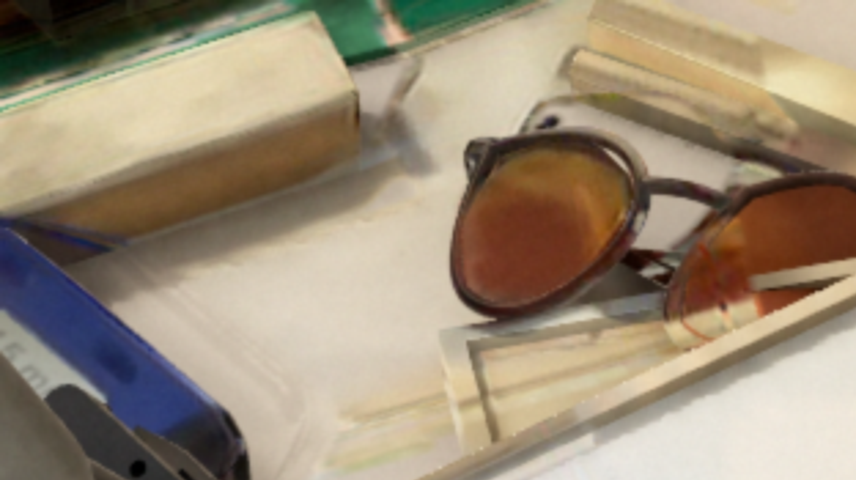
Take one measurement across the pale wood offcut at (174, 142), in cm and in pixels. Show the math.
Real size ≈ 5.0 cm
Edges: (148, 63), (200, 221)
Apparent size = √((200 - 148)² + (221 - 63)²) = 166 px
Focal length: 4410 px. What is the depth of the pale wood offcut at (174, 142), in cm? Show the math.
Distance from the camera = focal length × real size / apparent size = 4410 × 5.0 / 166 = 132.8 cm
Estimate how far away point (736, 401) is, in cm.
112.1
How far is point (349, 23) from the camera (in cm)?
133.7
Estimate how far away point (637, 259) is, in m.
1.254
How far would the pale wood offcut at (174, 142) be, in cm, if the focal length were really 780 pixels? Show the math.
Distance from the camera = focal length × real size / apparent size = 780 × 5.0 / 166 = 23.5 cm
